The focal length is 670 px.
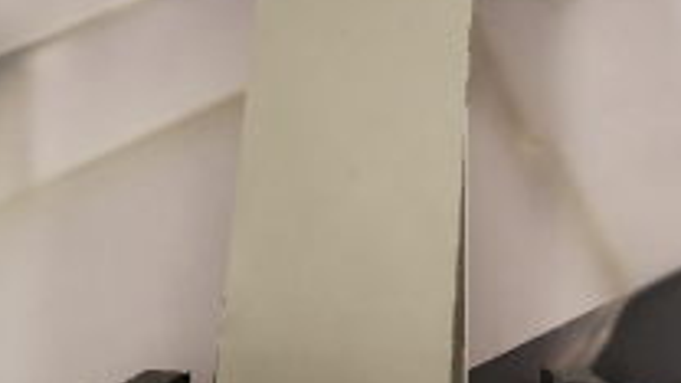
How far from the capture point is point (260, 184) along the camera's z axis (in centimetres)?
11.7

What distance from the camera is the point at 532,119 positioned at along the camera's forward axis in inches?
5.94

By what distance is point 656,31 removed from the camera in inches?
5.89

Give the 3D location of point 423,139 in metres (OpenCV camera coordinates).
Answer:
(0.015, -0.009, 0.115)

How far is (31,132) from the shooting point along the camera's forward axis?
160 millimetres

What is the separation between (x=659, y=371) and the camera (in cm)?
14.5

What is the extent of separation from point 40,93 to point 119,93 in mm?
18

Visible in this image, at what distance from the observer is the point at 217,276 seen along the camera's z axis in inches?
6.09

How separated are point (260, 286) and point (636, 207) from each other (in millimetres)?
88

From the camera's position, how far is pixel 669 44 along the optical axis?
149mm

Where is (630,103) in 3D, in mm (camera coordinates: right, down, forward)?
(68, -21, 149)

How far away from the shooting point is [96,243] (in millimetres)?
157

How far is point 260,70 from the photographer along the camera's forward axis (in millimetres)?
118

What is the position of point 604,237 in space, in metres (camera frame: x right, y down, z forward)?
(0.060, 0.010, 0.148)

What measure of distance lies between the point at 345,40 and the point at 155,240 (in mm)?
69
